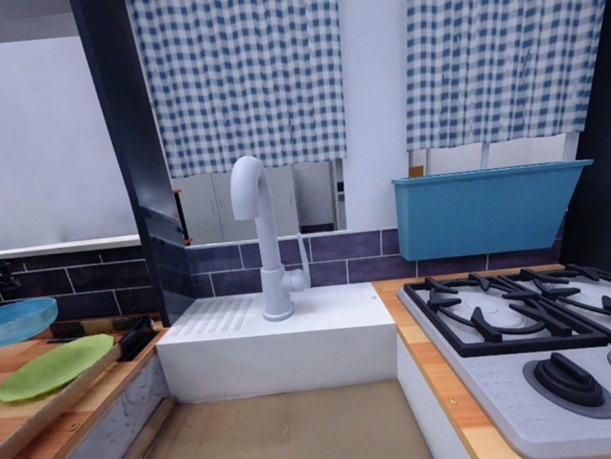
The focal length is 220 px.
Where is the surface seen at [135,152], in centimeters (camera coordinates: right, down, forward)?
(-22.7, -10.3, 29.4)

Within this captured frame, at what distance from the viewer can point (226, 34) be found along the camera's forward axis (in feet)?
0.998

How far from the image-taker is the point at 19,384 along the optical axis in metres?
0.247

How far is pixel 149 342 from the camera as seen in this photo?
0.301m

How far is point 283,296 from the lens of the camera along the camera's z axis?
0.318m

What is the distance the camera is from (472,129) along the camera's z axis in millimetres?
328

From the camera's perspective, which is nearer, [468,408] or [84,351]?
[468,408]

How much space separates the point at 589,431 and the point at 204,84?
0.511 meters

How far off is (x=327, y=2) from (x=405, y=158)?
0.777 ft

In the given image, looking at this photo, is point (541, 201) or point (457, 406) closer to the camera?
point (457, 406)

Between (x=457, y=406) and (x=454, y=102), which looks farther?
(x=454, y=102)

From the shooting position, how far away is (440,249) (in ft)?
1.135

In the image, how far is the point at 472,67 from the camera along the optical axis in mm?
312

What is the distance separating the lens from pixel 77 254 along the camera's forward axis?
354 mm

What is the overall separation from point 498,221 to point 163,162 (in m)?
0.523

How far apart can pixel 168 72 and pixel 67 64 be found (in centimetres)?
11.8

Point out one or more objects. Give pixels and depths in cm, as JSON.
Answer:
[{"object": "tap lever", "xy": [300, 282], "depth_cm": 31.1}, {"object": "knob", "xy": [556, 380], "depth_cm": 16.9}, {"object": "blue bowl", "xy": [45, 312], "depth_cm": 25.3}, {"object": "green plate", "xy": [32, 384], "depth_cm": 24.8}, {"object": "cardboard fence", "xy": [42, 429], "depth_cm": 19.1}, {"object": "tap spout", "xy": [254, 202], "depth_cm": 21.4}]

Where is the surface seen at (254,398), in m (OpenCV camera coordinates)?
(-0.072, 0.237, 0.310)
